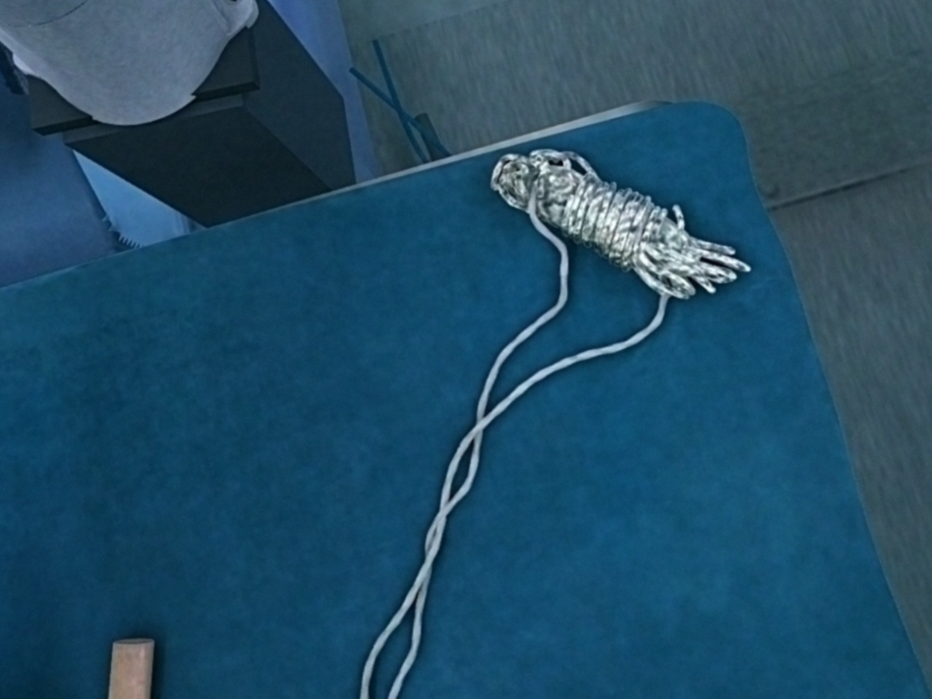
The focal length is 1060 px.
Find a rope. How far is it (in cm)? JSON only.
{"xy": [616, 220], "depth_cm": 70.1}
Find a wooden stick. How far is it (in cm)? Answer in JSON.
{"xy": [138, 674], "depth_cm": 68.1}
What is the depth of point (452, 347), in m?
0.74
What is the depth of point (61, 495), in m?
0.73
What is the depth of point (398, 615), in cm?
69.0
